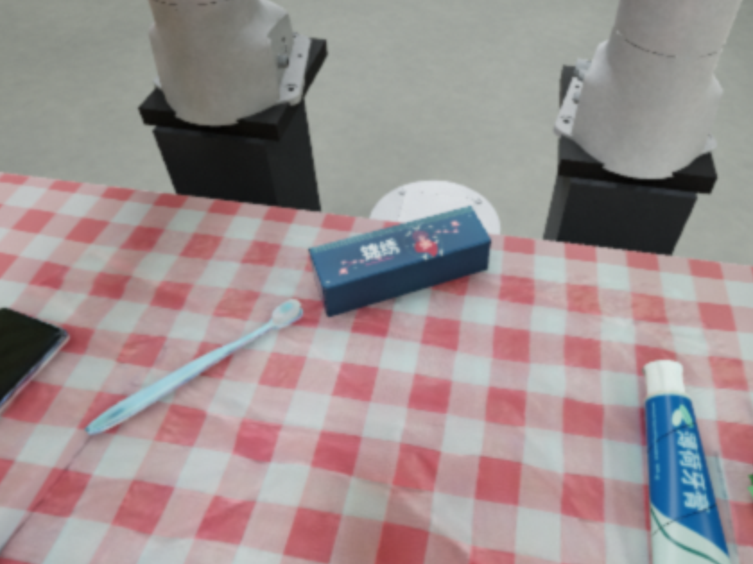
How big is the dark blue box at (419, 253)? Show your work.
Real size ≈ 16.1 cm
Edge pixels: (315, 283), (488, 234)
Size in pixels = √((488 - 315)² + (283 - 234)²) = 180 px
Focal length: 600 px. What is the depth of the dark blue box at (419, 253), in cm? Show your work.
Distance = focal length · real size / size in pixels = 600 · 16.1 / 180 = 53.7 cm
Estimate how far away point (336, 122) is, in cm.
194.1
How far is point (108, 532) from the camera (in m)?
0.409
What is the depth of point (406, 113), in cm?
198.8
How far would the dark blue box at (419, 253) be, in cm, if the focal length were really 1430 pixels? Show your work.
Distance = focal length · real size / size in pixels = 1430 · 16.1 / 180 = 127.9 cm
